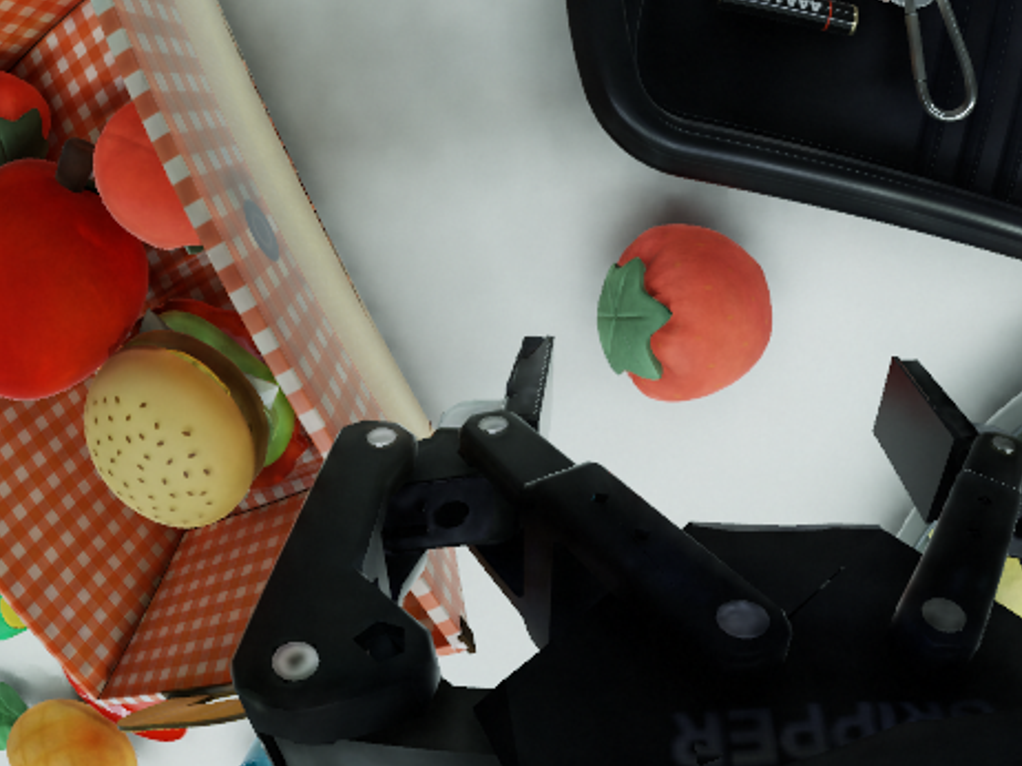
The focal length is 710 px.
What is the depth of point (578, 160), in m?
0.224
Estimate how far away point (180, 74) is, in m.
0.142
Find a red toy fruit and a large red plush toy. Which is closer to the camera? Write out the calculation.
Red toy fruit: pixel (658, 299), depth: about 19.5 cm
Large red plush toy: pixel (34, 268), depth: about 16.6 cm
Compare the depths: 16.6 < 19.5
Closer to the camera: large red plush toy
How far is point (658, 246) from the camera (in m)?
0.202
